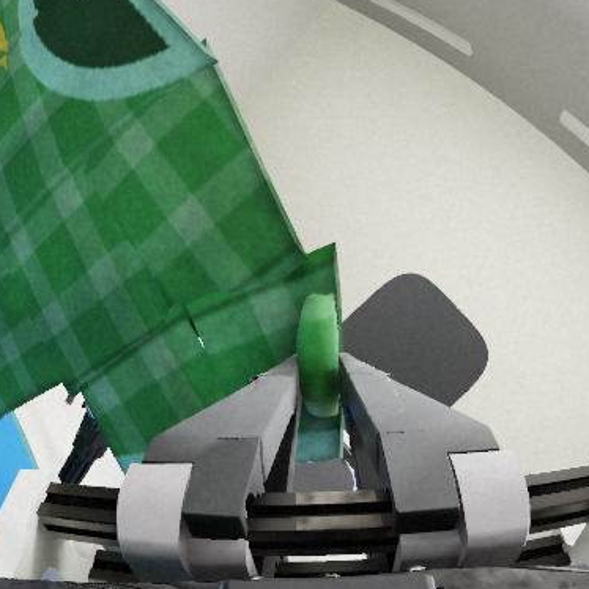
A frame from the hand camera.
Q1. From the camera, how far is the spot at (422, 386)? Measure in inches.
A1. About 53.6 in.

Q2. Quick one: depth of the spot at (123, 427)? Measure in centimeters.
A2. I'd say 18.7 cm.

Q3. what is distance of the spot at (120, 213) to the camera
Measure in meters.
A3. 0.167 m from the camera.

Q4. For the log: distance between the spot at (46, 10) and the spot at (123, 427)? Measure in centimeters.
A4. The distance is about 20.3 cm.

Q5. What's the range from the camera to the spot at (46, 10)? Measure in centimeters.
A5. The spot at (46, 10) sits about 15.6 cm away.

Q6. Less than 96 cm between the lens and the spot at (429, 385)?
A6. Nope

